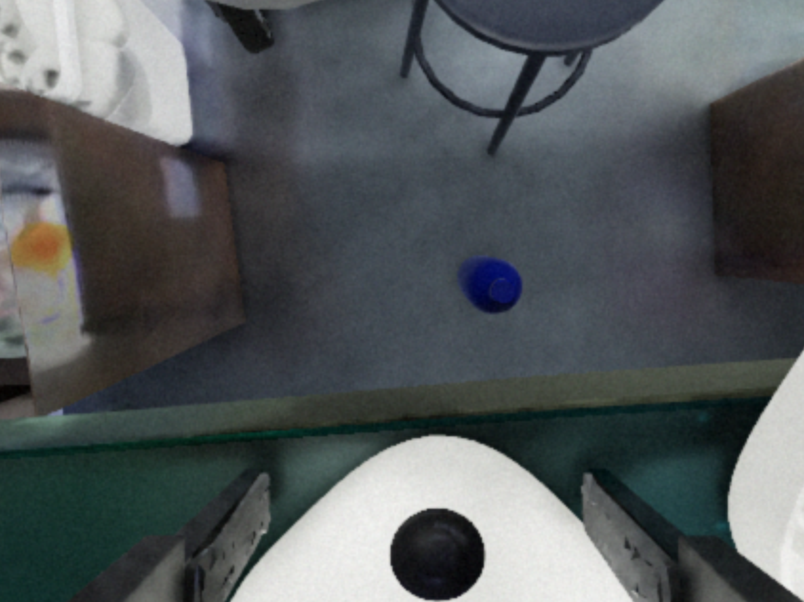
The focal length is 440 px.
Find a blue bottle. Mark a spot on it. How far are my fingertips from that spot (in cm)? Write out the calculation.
Where the fingertips would meet: pixel (426, 502), depth ≈ 11.5 cm
Blue bottle: pixel (473, 288), depth ≈ 68.1 cm
Ahead = object depth − fingertip depth = 68.1 − 11.5 = 56.6 cm
Right of the fingertips ≈ 8.7 cm
Down from the fingertips ≈ -3.2 cm
Total distance = √(ahead² + right² + down²) = √(56.6² + 8.7² + (-3.2)²) = 57.4 cm
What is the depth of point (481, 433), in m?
0.12
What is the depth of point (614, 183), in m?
0.87
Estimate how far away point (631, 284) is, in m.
0.88
